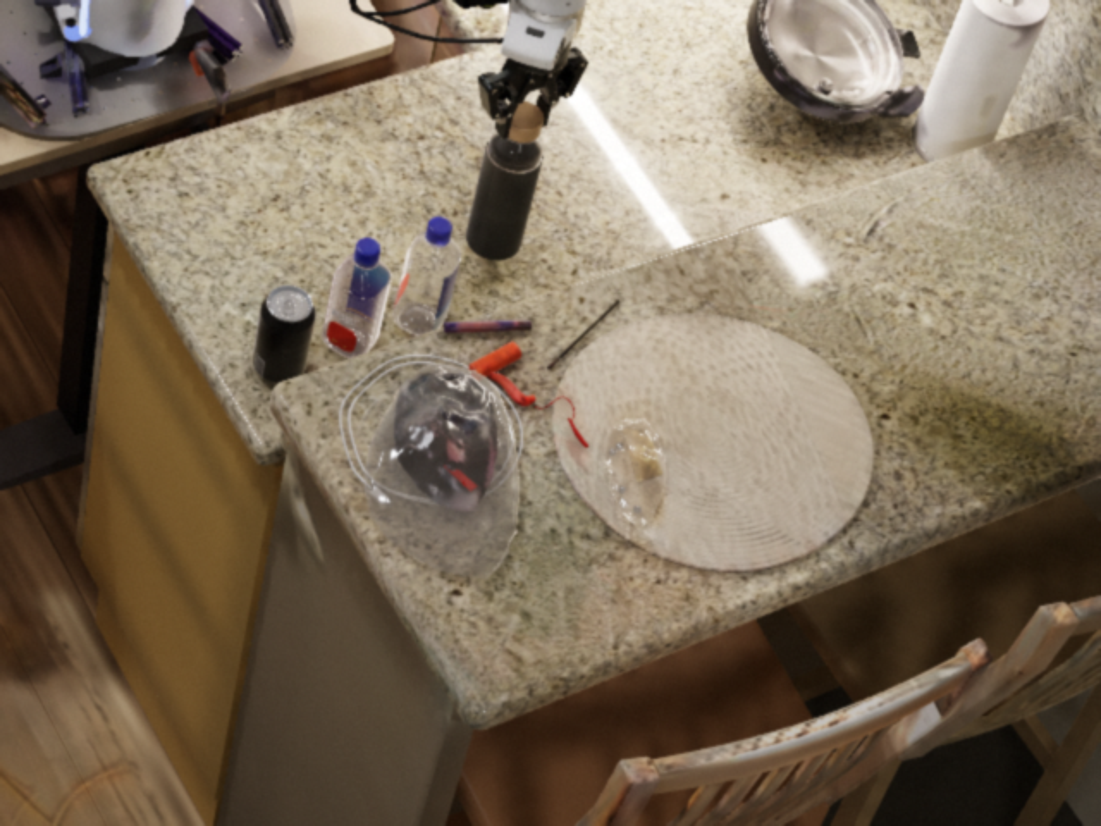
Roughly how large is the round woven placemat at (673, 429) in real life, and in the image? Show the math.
True span ≈ 38.4 cm
Edge pixels: (557, 391), (866, 494)
Apparent span = sqrt((866 - 557)^2 + (494 - 391)^2) = 326 px
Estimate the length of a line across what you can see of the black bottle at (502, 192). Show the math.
True span ≈ 7.2 cm
Edge pixels: (476, 187), (533, 200)
Apparent span = sqrt((533 - 476)^2 + (200 - 187)^2) = 58 px
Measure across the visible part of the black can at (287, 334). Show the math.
True span ≈ 6.6 cm
Edge pixels: (256, 329), (311, 339)
Apparent span = sqrt((311 - 256)^2 + (339 - 329)^2) = 56 px
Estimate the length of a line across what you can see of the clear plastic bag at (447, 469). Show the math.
True span ≈ 17.6 cm
Edge pixels: (366, 460), (519, 477)
Apparent span = sqrt((519 - 366)^2 + (477 - 460)^2) = 154 px
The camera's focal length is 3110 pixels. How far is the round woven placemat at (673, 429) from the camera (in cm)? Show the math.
Distance from the camera = focal length * true span / apparent span = 3110 * 38.4 / 326 = 366.3 cm
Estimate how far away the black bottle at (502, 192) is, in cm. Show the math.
Distance from the camera = focal length * true span / apparent span = 3110 * 7.2 / 58 = 386.1 cm
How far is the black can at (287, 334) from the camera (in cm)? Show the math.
Distance from the camera = focal length * true span / apparent span = 3110 * 6.6 / 56 = 366.5 cm
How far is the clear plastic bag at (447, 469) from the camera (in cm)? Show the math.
Distance from the camera = focal length * true span / apparent span = 3110 * 17.6 / 154 = 355.4 cm
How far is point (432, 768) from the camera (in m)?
3.593
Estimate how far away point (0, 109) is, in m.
4.011
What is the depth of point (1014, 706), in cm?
384.2
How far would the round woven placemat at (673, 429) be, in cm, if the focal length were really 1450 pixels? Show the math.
Distance from the camera = focal length * true span / apparent span = 1450 * 38.4 / 326 = 170.8 cm
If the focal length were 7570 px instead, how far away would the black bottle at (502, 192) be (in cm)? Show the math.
Distance from the camera = focal length * true span / apparent span = 7570 * 7.2 / 58 = 939.7 cm
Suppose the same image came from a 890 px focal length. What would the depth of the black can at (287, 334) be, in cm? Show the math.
Distance from the camera = focal length * true span / apparent span = 890 * 6.6 / 56 = 104.9 cm
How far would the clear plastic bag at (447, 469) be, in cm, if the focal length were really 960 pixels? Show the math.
Distance from the camera = focal length * true span / apparent span = 960 * 17.6 / 154 = 109.7 cm
